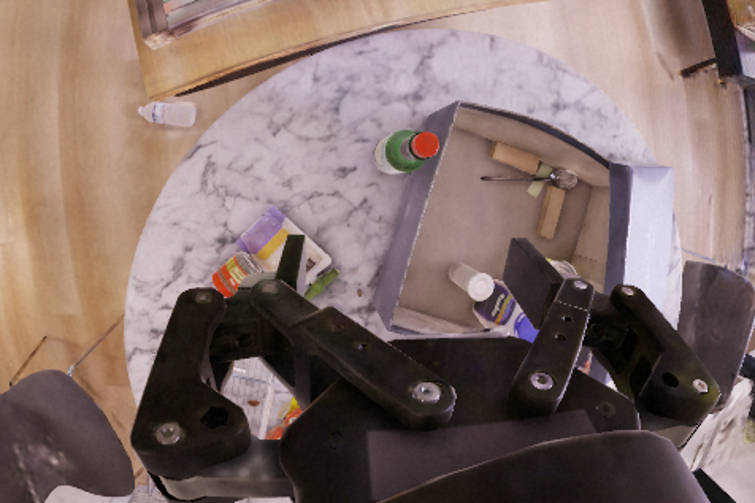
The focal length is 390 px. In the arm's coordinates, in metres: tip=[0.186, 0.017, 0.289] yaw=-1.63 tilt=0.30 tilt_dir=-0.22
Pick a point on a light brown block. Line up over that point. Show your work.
Light brown block: at (503, 154)
Going straight down, the gripper lands at: (344, 200)
Offset right in the image ≈ 0.221 m
Offset up in the image ≈ 0.071 m
Image right, in the arm's axes = (cos(yaw), sin(yaw)) = (cos(-1.63), sin(-1.63)) = (-0.059, -0.998)
Image up, in the arm's axes = (-sin(yaw), cos(yaw)) = (0.998, -0.059)
Move = offset right · image right + offset up · image up = 0.221 · (-0.059, -0.998) + 0.071 · (0.998, -0.059) = (0.058, -0.225) m
Goal = tip + move = (0.186, 0.017) + (0.058, -0.225) = (0.244, -0.208) m
Length of the move = √(0.058² + (-0.225)²) = 0.232 m
Lined up already (within 0.02 m)? 0.232 ≥ 0.02, so no
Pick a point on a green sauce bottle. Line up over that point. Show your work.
Green sauce bottle: at (400, 157)
Going straight down, the gripper lands at: (344, 200)
Offset right in the image ≈ 0.050 m
Offset up in the image ≈ 0.052 m
Image right, in the arm's axes = (cos(yaw), sin(yaw)) = (cos(-1.63), sin(-1.63)) = (-0.059, -0.998)
Image up, in the arm's axes = (-sin(yaw), cos(yaw)) = (0.998, -0.059)
Move = offset right · image right + offset up · image up = 0.050 · (-0.059, -0.998) + 0.052 · (0.998, -0.059) = (0.049, -0.053) m
Goal = tip + move = (0.186, 0.017) + (0.049, -0.053) = (0.235, -0.036) m
Length of the move = √(0.049² + (-0.053)²) = 0.072 m
Lined up already (within 0.02 m)? 0.072 ≥ 0.02, so no
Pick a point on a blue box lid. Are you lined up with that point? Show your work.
Blue box lid: at (630, 237)
Going straight down, the gripper lands at: (344, 200)
Offset right in the image ≈ 0.361 m
Offset up in the image ≈ -0.029 m
Image right, in the arm's axes = (cos(yaw), sin(yaw)) = (cos(-1.63), sin(-1.63)) = (-0.059, -0.998)
Image up, in the arm's axes = (-sin(yaw), cos(yaw)) = (0.998, -0.059)
Move = offset right · image right + offset up · image up = 0.361 · (-0.059, -0.998) + (-0.029) · (0.998, -0.059) = (-0.050, -0.359) m
Goal = tip + move = (0.186, 0.017) + (-0.050, -0.359) = (0.136, -0.342) m
Length of the move = √((-0.050)² + (-0.359)²) = 0.362 m
Lined up (within 0.02 m)? 0.362 ≥ 0.02, so no
